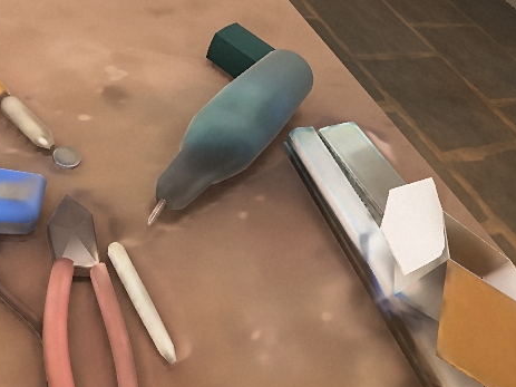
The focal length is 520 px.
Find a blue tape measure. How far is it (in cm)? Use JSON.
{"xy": [21, 200], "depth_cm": 40.0}
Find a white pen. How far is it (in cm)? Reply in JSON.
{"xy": [164, 347], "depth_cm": 37.0}
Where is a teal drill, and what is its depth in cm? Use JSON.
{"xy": [230, 116], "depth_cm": 48.3}
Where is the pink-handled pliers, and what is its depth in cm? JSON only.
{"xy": [66, 238], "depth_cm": 40.1}
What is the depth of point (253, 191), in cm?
51.9
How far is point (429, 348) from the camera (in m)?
0.42
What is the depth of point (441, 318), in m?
0.35
